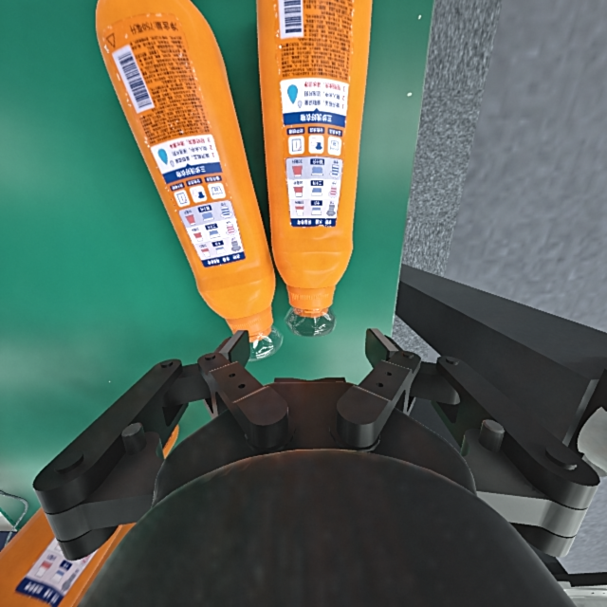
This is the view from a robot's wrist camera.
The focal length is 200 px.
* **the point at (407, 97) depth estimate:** 8.2 inches
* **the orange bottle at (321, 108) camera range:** 6.1 inches
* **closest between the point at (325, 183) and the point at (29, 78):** the point at (325, 183)
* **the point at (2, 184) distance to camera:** 9.2 inches
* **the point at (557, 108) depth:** 33.0 inches
